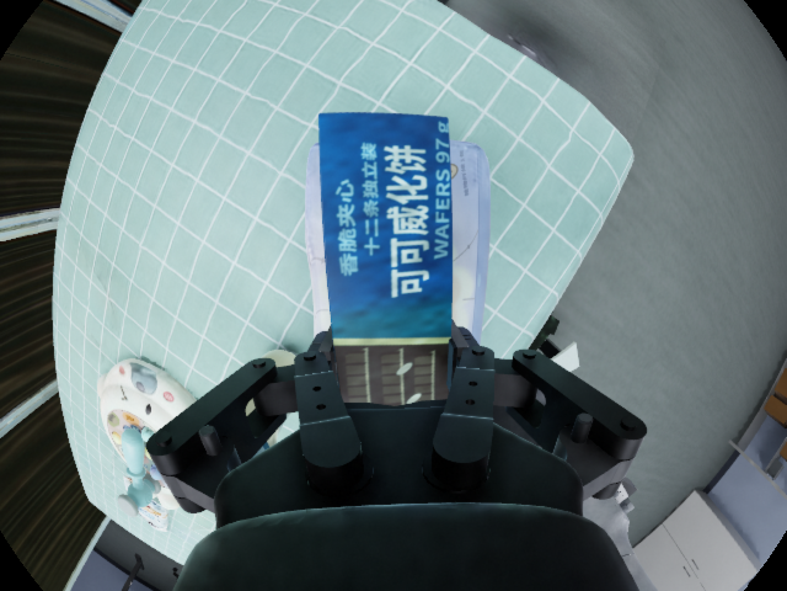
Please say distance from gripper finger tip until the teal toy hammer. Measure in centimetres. My estimate: 42 centimeters.
